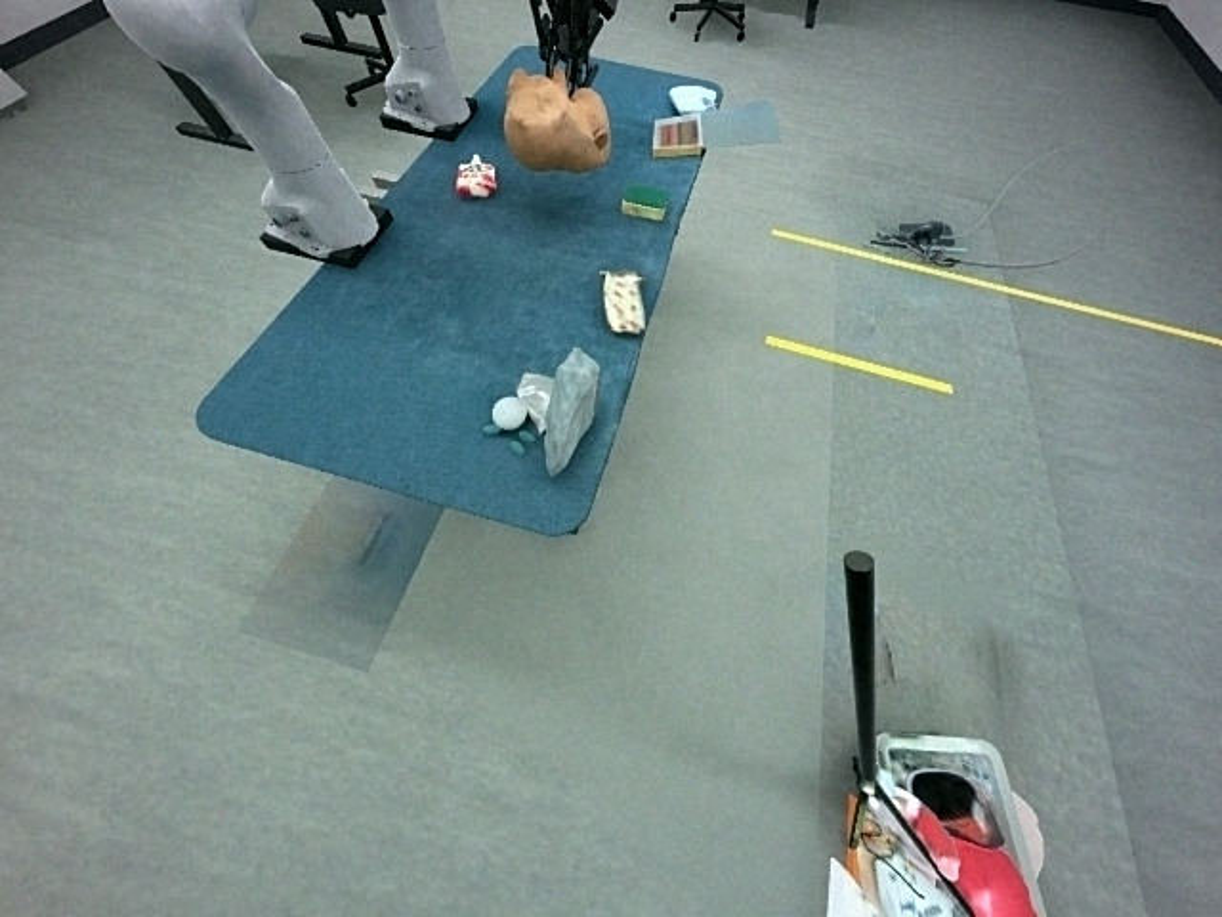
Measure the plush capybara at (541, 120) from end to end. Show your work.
Actual size ≈ 19.8 cm
Opposite edges: (504, 120), (606, 120)
Size in pixels = 606 − 504 = 102 px
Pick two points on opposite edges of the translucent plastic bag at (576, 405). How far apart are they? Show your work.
Actual size ≈ 12.5 cm
Opposite edges: (534, 423), (601, 396)
Size in pixels = √((601 − 534)² + (423 − 396)²) = 72 px
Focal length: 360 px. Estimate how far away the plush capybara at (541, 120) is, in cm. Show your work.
Depth = focal length × actual size ÷ size in pixels = 360 × 19.8 ÷ 102 = 69.9 cm
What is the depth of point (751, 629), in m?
1.22
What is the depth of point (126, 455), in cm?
135.0
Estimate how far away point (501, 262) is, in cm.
80.4
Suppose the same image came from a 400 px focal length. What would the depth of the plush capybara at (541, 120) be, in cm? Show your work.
Depth = focal length × actual size ÷ size in pixels = 400 × 19.8 ÷ 102 = 77.6 cm
